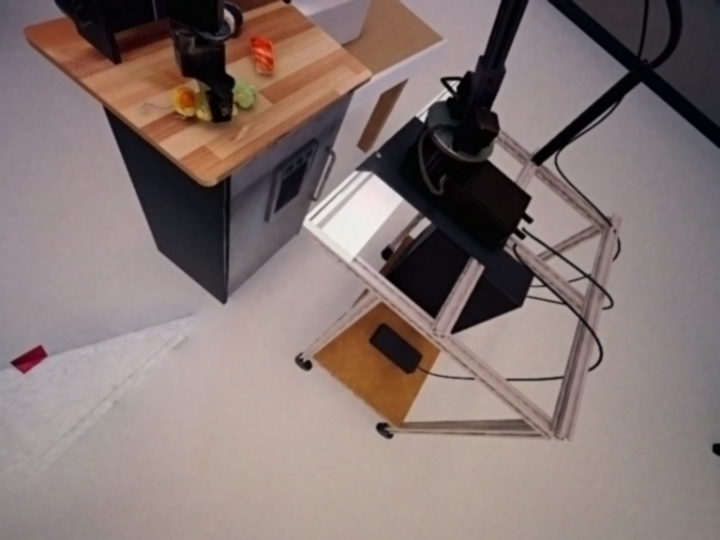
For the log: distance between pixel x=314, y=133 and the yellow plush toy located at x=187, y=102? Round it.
approx. 0.26 meters

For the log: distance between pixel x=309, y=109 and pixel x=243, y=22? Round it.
approx. 0.19 meters

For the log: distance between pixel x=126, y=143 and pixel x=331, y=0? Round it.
approx. 0.49 meters

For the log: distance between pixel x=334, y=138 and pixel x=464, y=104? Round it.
approx. 0.37 meters

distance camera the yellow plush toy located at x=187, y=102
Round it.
approx. 0.40 meters

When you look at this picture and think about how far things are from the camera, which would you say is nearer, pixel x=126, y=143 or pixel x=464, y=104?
pixel x=464, y=104

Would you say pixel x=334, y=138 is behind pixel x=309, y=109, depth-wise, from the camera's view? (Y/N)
Y

